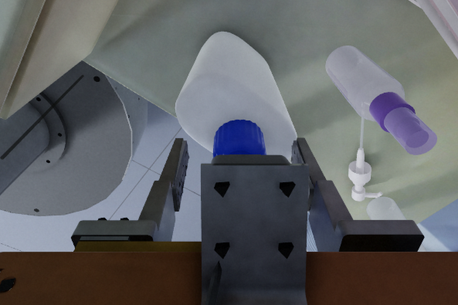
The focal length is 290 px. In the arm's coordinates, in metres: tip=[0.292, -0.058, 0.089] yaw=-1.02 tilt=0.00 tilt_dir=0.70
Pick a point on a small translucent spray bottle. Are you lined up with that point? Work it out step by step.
Small translucent spray bottle: at (357, 90)
Where the gripper would land: (239, 135)
Offset right in the image ≈ 0.093 m
Offset up in the image ≈ 0.005 m
Image right, in the arm's axes = (cos(yaw), sin(yaw)) = (cos(-1.02), sin(-1.02)) = (0.523, -0.852)
Image up, in the arm's axes = (-sin(yaw), cos(yaw)) = (0.852, 0.523)
Move = offset right × image right + offset up × image up = 0.093 × (0.523, -0.852) + 0.005 × (0.852, 0.523) = (0.053, -0.077) m
New position = tip + move = (0.292, -0.058) + (0.053, -0.077) = (0.345, -0.135) m
Length of the move = √(0.053² + (-0.077)²) = 0.093 m
Lined up (within 0.02 m)? 0.093 ≥ 0.02, so no
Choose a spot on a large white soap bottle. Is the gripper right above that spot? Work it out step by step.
Large white soap bottle: at (209, 87)
Where the gripper would land: (239, 135)
Offset right in the image ≈ -0.018 m
Offset up in the image ≈ 0.028 m
Image right, in the arm's axes = (cos(yaw), sin(yaw)) = (cos(-1.02), sin(-1.02)) = (0.523, -0.852)
Image up, in the arm's axes = (-sin(yaw), cos(yaw)) = (0.852, 0.523)
Move = offset right × image right + offset up × image up = -0.018 × (0.523, -0.852) + 0.028 × (0.852, 0.523) = (0.014, 0.030) m
New position = tip + move = (0.292, -0.058) + (0.014, 0.030) = (0.306, -0.028) m
Length of the move = √(0.014² + 0.030²) = 0.033 m
Lined up (within 0.02 m)? 0.033 ≥ 0.02, so no
